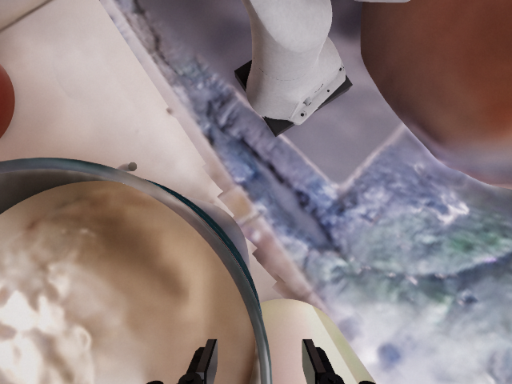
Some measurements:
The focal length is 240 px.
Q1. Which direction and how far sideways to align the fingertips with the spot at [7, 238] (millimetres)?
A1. left: 225 millimetres

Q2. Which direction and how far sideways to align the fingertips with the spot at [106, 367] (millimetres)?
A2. left: 125 millimetres

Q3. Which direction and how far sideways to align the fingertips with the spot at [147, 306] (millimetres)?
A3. left: 98 millimetres

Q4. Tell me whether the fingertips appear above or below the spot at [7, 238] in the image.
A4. below

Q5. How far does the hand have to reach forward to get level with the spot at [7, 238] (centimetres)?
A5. 3.5 centimetres

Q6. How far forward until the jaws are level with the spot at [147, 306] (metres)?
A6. 0.034 metres

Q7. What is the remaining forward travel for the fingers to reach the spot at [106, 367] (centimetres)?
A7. 2.1 centimetres

